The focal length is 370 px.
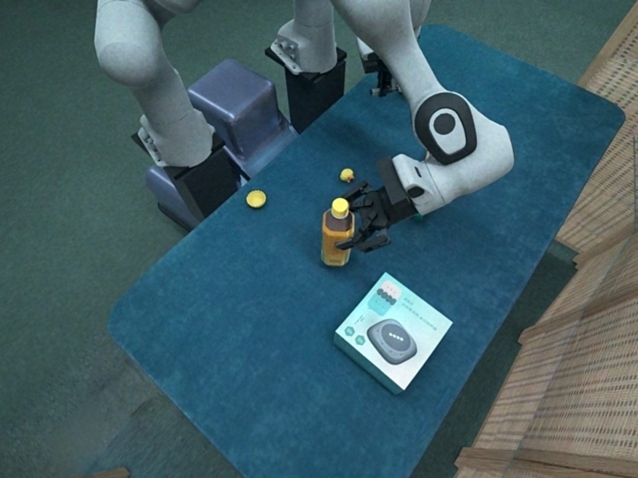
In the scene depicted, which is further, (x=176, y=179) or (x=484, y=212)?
(x=176, y=179)

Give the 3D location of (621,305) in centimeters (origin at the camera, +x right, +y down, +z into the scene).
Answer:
(77.2, 17.1, 93.6)

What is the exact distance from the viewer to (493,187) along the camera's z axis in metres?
0.940

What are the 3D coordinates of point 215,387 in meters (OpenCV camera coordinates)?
(-0.207, 0.296, 0.730)

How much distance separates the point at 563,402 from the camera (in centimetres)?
91.1

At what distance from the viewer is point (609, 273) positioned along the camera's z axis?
3.864ft

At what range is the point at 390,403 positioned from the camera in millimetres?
713

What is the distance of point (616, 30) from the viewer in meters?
0.965

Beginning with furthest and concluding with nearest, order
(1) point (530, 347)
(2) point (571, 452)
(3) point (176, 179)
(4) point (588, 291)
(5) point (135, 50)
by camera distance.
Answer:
(1) point (530, 347) > (4) point (588, 291) > (3) point (176, 179) > (2) point (571, 452) > (5) point (135, 50)

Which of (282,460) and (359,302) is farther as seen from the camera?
(359,302)

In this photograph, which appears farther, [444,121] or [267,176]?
[267,176]

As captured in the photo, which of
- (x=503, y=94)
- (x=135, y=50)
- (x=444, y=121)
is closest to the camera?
(x=444, y=121)

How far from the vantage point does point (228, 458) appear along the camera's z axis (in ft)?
2.215

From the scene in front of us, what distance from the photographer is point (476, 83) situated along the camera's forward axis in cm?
111.4

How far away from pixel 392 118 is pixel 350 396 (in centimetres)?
75.0

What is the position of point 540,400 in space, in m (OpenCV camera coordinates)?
(0.619, 0.453, 1.028)

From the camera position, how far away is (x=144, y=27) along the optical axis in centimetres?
65.5

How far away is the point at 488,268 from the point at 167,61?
2.671ft

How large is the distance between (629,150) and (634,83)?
223 mm

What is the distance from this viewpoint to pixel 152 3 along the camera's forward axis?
0.684m

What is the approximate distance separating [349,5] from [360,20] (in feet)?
0.086

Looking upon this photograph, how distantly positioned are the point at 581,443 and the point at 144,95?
116.0cm

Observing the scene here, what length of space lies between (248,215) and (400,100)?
0.572 metres
